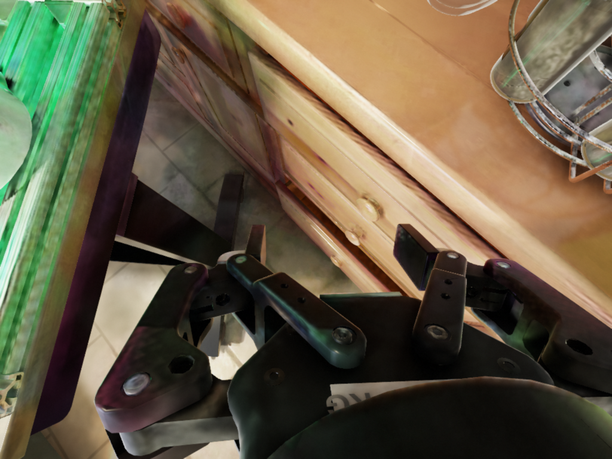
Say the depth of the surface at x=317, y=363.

7.3cm

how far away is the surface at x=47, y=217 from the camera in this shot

30.8cm

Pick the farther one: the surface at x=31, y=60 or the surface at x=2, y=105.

the surface at x=31, y=60

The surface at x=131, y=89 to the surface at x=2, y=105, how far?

17.7cm

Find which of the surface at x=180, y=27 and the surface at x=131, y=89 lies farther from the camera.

the surface at x=180, y=27

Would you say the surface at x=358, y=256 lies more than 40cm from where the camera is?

yes

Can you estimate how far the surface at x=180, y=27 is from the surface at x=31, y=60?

25.9cm

